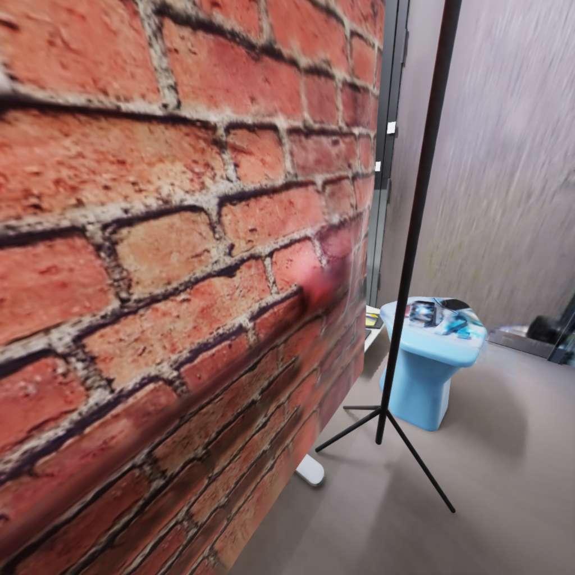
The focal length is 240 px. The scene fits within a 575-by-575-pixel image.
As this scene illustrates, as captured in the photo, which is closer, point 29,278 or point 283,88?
point 29,278

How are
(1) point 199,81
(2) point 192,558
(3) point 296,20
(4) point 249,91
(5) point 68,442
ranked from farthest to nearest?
1. (2) point 192,558
2. (3) point 296,20
3. (4) point 249,91
4. (1) point 199,81
5. (5) point 68,442

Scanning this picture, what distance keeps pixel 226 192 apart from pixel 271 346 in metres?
0.210

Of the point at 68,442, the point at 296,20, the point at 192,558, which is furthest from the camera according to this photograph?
the point at 192,558

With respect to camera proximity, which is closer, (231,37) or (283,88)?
(231,37)

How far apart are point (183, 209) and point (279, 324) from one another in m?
0.194

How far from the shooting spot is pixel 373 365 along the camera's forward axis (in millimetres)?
1350

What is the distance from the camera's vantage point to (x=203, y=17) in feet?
0.663

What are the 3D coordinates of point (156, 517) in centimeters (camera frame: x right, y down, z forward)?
(-14.6, 25.6, 26.2)

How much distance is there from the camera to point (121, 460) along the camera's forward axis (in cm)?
20.8

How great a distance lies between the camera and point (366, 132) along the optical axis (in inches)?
18.72

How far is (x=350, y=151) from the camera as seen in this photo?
1.392 feet

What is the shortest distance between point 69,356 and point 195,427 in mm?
159

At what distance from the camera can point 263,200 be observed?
0.286 m

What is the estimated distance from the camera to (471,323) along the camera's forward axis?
35.65 inches

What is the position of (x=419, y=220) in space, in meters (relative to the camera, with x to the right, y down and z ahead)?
(0.273, -0.137, 0.485)

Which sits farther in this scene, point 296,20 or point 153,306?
point 296,20

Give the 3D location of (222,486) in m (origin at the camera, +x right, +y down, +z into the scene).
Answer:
(-0.096, 0.291, 0.344)

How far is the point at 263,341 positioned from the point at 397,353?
19.50 inches

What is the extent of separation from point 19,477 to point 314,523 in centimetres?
94.5

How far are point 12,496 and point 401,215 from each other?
1682 millimetres

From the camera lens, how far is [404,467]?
2.959ft

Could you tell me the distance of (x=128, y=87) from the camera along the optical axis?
173 millimetres
